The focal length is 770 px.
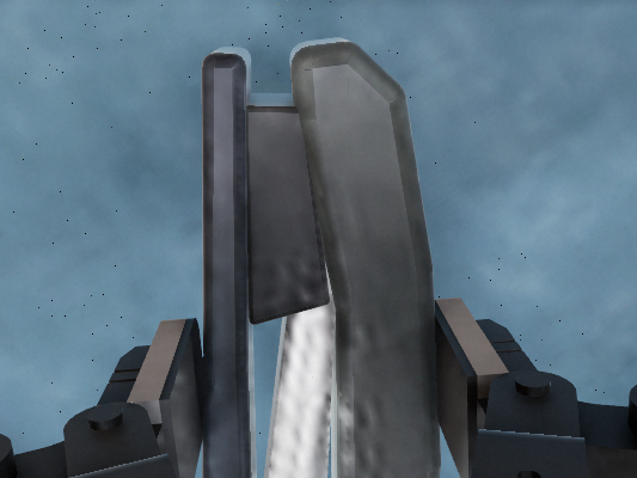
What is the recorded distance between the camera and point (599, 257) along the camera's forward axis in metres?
0.228

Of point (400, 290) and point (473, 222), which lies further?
point (473, 222)

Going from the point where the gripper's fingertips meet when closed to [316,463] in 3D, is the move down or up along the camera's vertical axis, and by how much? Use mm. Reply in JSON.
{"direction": "down", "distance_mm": 20}

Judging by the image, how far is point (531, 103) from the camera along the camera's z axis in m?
0.213

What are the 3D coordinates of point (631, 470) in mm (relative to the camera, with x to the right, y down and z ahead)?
(42, 31, 105)

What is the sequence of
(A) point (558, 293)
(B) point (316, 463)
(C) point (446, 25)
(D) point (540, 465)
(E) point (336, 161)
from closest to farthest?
(D) point (540, 465) → (E) point (336, 161) → (B) point (316, 463) → (C) point (446, 25) → (A) point (558, 293)

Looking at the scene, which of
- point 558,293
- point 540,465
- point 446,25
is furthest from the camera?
point 558,293

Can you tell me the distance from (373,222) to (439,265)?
9.5 cm

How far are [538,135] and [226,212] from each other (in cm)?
11.6

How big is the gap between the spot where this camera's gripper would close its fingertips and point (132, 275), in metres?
0.091

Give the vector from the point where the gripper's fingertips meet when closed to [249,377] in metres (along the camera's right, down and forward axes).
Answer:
(-0.013, 0.002, -0.006)

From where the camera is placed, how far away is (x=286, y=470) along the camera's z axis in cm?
15.4

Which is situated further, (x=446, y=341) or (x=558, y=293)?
(x=558, y=293)

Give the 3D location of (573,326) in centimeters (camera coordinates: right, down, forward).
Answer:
(7.7, 2.7, 23.4)

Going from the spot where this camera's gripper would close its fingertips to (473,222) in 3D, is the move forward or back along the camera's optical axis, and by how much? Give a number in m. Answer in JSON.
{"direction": "forward", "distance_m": 0.071}

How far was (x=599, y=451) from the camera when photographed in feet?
0.346

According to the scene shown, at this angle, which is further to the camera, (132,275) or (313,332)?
(132,275)

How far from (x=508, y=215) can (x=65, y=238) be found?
0.128 meters

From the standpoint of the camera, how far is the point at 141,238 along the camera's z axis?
0.222 m

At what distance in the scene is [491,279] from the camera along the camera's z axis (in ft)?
0.750

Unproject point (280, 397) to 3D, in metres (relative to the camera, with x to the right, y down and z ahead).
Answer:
(-0.007, 0.031, 0.150)

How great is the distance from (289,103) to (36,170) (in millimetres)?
108

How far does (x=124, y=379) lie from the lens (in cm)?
13.5

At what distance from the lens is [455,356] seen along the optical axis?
127mm

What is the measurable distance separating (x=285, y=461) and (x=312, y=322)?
0.031m

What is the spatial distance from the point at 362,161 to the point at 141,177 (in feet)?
0.333

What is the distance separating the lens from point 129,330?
230 mm
